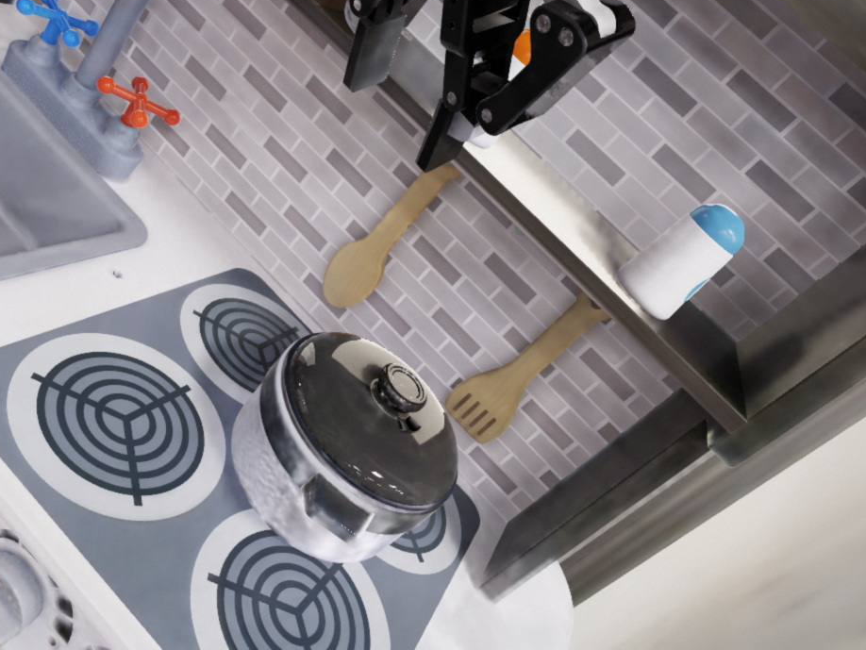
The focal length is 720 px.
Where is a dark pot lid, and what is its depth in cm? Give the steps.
Pixel: (366, 429)
Endpoints: (294, 343), (448, 498)
Apparent size = √((448 - 294)² + (498 - 343)²) = 218 px
Real size ≈ 11.9 cm
Distance = focal length · real size / apparent size = 720 · 11.9 / 218 = 39.3 cm
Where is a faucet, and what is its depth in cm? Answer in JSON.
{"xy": [108, 37], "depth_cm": 49.3}
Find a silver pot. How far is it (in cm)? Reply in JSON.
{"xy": [352, 525], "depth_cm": 34.3}
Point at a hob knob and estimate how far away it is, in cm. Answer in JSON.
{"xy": [6, 591], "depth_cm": 32.4}
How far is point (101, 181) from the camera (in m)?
0.50
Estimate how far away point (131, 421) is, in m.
0.38
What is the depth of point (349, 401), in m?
0.38
